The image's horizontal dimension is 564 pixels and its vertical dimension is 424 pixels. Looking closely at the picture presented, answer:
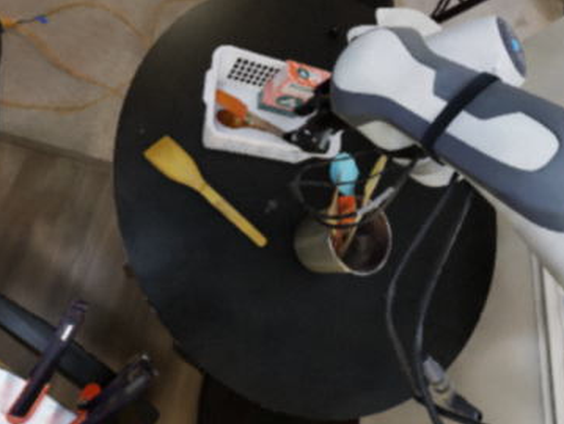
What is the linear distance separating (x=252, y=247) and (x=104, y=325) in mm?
819

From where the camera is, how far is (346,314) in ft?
2.825

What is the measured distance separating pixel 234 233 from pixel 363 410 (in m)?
0.457

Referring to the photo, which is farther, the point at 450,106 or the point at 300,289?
the point at 300,289

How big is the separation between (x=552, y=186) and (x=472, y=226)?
3.239 feet

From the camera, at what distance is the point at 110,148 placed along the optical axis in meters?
1.438

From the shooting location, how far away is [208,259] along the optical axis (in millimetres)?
757

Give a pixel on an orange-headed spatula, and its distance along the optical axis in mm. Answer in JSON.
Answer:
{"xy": [236, 106], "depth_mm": 761}

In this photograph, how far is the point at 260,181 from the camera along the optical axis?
0.825 meters

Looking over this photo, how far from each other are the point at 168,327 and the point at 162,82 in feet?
1.537

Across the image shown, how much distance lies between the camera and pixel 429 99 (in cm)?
24.7

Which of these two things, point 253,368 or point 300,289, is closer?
point 253,368

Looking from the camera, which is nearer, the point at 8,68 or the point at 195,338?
the point at 195,338

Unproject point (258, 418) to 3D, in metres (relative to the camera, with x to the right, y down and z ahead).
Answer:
(-0.050, 0.497, 1.026)

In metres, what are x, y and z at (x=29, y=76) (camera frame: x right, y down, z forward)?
(-0.885, -0.491, 1.364)

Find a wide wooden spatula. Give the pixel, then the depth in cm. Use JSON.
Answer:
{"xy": [187, 171], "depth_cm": 75.7}

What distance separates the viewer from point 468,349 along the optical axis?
3.878 ft

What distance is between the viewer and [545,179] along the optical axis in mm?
185

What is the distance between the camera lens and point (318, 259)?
0.761 metres
